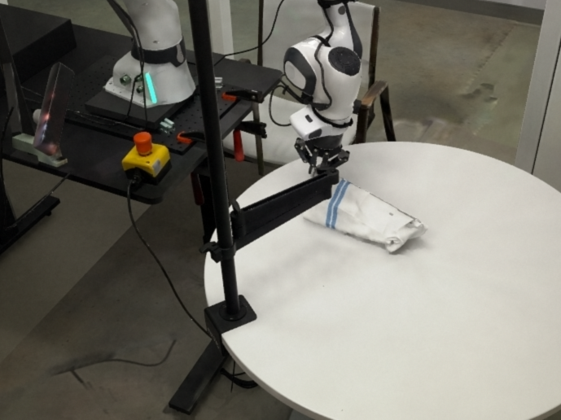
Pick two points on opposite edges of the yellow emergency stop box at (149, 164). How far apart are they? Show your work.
Actual size ≈ 10.5 cm
Edges: (123, 167), (170, 162)
Size in pixels = √((170 − 123)² + (167 − 162)²) = 47 px
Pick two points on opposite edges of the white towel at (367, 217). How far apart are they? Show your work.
Actual size ≈ 10.1 cm
Edges: (357, 236), (378, 197)
Size in pixels = √((378 − 357)² + (236 − 197)²) = 44 px
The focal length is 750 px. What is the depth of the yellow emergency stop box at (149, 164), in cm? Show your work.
Distance from the camera = focal length × actual size ÷ size in pixels = 750 × 10.5 ÷ 47 = 167.6 cm
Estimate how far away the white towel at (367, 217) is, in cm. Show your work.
Distance from the camera = focal length × actual size ÷ size in pixels = 750 × 10.1 ÷ 44 = 172.2 cm
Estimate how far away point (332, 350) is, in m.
1.442
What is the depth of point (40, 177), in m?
3.052
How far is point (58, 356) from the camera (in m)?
2.321
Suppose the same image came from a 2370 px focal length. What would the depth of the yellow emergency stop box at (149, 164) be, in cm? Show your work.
Distance from the camera = focal length × actual size ÷ size in pixels = 2370 × 10.5 ÷ 47 = 529.5 cm
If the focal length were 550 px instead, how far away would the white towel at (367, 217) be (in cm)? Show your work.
Distance from the camera = focal length × actual size ÷ size in pixels = 550 × 10.1 ÷ 44 = 126.2 cm
